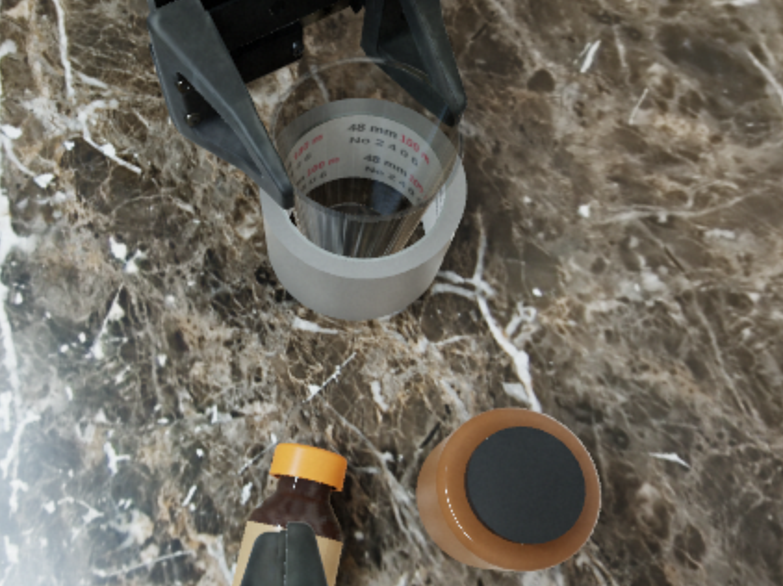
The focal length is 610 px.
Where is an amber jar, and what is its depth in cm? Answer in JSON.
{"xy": [440, 501], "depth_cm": 23.8}
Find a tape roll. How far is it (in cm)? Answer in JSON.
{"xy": [318, 279], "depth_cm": 27.9}
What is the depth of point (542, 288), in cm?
32.0
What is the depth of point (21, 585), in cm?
28.3
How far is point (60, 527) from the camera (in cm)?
29.0
